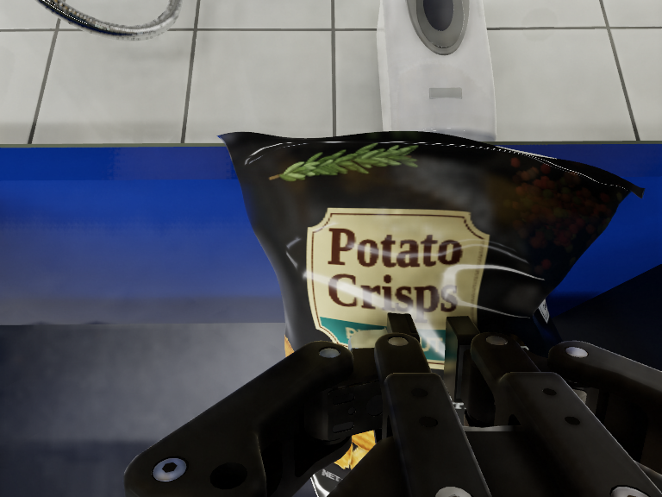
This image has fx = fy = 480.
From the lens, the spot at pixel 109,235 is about 29.4 cm away.
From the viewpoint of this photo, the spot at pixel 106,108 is 65.9 cm away.
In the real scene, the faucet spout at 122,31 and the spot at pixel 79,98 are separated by 15.9 cm, point to point.
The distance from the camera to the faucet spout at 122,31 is 55.4 cm.
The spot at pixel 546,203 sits 14.0 cm from the camera.
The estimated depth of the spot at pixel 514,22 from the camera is 71.4 cm.
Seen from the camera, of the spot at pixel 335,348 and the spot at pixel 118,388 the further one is the spot at pixel 118,388.
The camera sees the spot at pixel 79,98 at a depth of 66.4 cm.
